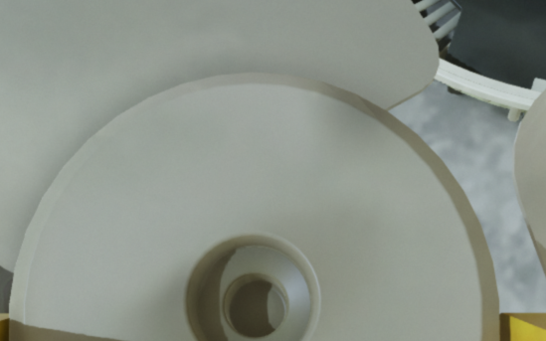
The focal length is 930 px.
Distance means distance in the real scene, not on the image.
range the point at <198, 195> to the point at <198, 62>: 2 centimeters
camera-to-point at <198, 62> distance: 11 centimeters
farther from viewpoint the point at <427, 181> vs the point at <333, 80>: the point at <333, 80>
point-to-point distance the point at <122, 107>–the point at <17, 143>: 1 centimeter
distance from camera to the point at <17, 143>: 9 centimeters
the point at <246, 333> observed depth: 9 centimeters
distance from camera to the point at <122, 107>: 10 centimeters
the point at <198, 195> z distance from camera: 9 centimeters
